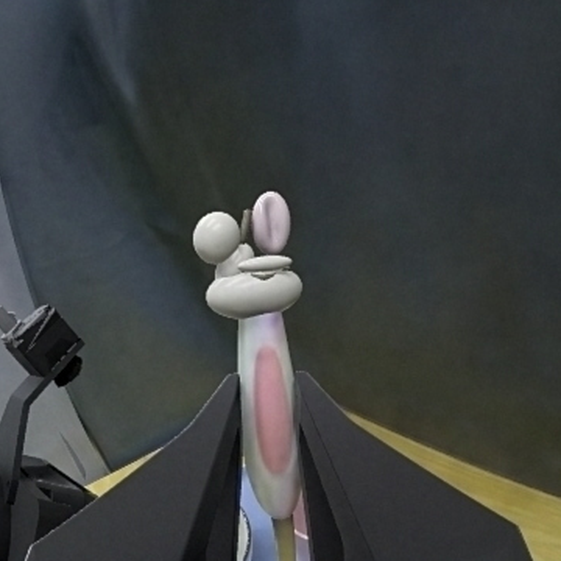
* **camera-to-point (x=518, y=265) distance:** 18.7 centimetres
* **the spoon near (x=251, y=295) observed depth:** 10.1 centimetres
* **point (x=181, y=293) vs point (x=508, y=557) farther:** point (x=181, y=293)
* **distance point (x=303, y=309) to the spoon near (x=251, y=295):** 28.2 centimetres
* **foreground pick, point (x=303, y=309) vs point (x=546, y=419):** point (x=546, y=419)
